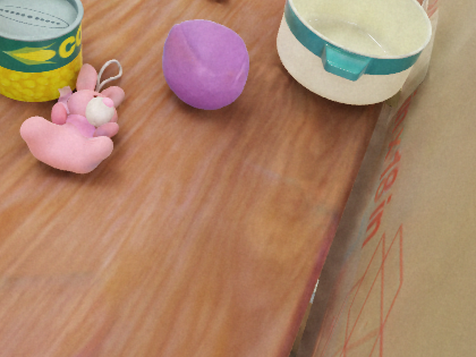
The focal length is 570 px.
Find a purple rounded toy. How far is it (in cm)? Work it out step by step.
Position in the image: (213, 66)
Opposite edges: (162, 56), (248, 73)
Size in the image = √((248 − 162)² + (73 − 56)²) = 88 px
Real size ≈ 6.2 cm
Distance from the camera = focal length × real size / size in the image = 570 × 6.2 / 88 = 40.2 cm
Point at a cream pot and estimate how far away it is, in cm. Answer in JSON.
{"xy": [330, 28], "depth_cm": 54.0}
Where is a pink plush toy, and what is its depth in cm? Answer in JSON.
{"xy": [67, 144], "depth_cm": 34.6}
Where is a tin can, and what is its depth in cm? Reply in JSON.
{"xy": [45, 66], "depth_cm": 37.3}
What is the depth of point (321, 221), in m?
0.390
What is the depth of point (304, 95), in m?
0.472
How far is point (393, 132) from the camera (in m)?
0.485
